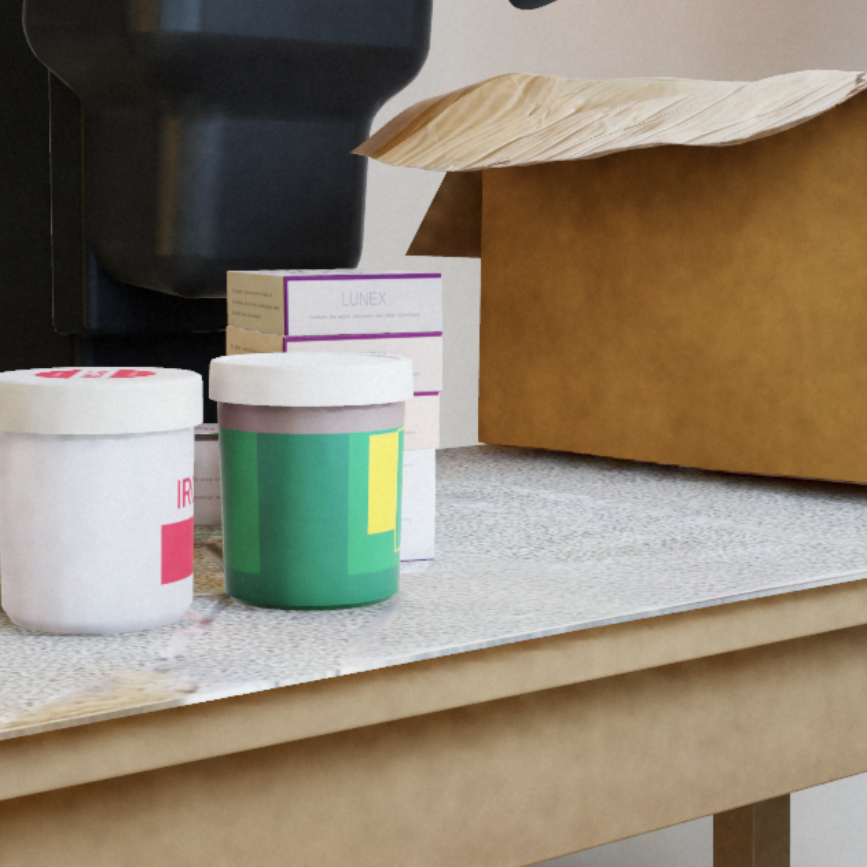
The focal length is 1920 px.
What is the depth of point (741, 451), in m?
1.083
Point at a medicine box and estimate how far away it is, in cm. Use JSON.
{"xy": [250, 301], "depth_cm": 88.6}
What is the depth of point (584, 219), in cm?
118.0
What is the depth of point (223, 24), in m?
1.299
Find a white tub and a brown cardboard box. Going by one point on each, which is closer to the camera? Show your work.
White tub: pixel (66, 504), depth ≈ 70.2 cm
Brown cardboard box: pixel (822, 331), depth ≈ 104.5 cm
Depths: 70.2 < 104.5
Closer to the camera: white tub
